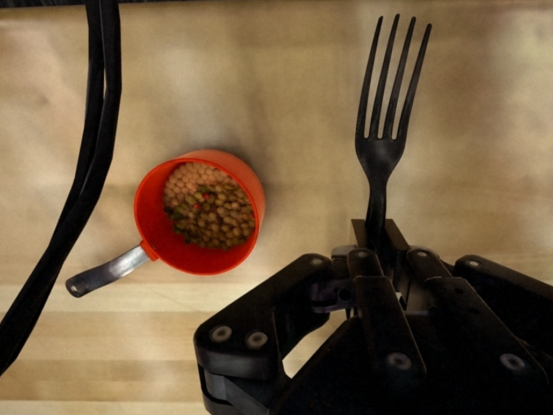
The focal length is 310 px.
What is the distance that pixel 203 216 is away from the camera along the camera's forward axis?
0.211 m

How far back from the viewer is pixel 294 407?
0.064 metres

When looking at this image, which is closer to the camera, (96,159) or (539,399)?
(539,399)

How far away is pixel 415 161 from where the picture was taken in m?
0.195

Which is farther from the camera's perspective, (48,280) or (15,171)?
(15,171)

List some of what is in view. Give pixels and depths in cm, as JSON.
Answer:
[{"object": "fork", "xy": [387, 150], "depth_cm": 14.4}, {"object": "dry lentils", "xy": [177, 185], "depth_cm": 20.7}, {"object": "red measuring cup", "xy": [150, 186], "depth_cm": 19.3}]

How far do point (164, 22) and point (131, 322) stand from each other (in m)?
0.221

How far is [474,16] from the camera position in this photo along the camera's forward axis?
16.6 cm

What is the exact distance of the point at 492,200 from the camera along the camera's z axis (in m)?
0.198

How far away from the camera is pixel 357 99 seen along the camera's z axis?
0.187 metres

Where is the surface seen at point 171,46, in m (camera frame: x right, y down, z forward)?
(-0.059, -0.092, 0.189)

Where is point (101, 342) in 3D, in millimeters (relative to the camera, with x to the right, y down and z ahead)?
(-149, 117, 276)

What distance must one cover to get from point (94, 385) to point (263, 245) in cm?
22.0

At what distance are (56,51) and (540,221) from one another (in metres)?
0.324

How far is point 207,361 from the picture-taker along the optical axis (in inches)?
3.18

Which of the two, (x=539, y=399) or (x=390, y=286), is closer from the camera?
(x=539, y=399)

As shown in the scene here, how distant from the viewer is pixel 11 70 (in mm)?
204

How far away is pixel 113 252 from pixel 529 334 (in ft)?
0.829
